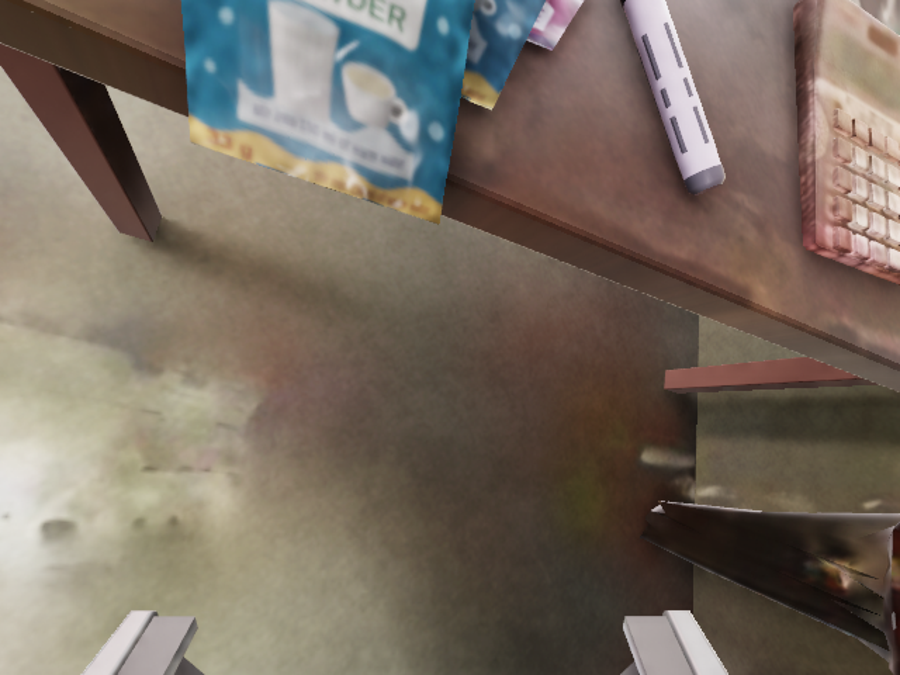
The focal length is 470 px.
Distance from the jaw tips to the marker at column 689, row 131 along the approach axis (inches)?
6.4 inches
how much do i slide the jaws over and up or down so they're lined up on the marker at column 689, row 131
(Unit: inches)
4.7 inches right, 3.9 inches up
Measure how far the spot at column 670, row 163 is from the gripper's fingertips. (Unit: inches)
8.7 inches
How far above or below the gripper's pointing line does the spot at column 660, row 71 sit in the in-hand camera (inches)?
4.9 inches up
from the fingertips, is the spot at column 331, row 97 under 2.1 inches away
no
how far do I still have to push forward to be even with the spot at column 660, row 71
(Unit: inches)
6.9 inches
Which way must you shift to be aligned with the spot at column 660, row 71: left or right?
right
